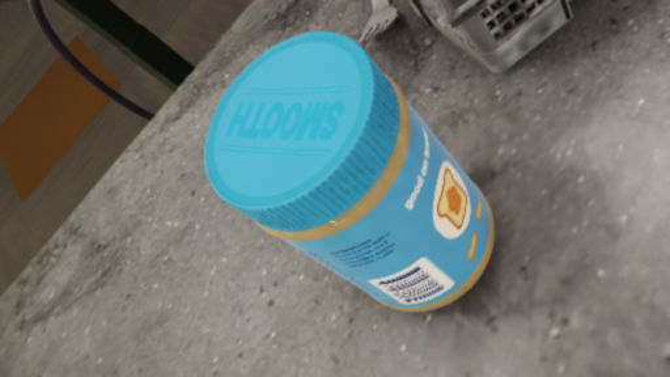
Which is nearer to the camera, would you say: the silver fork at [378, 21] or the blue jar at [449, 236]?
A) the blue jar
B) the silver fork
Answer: A)
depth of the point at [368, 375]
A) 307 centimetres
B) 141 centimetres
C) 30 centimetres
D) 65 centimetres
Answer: C)
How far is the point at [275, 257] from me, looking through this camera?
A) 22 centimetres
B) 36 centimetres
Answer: B)
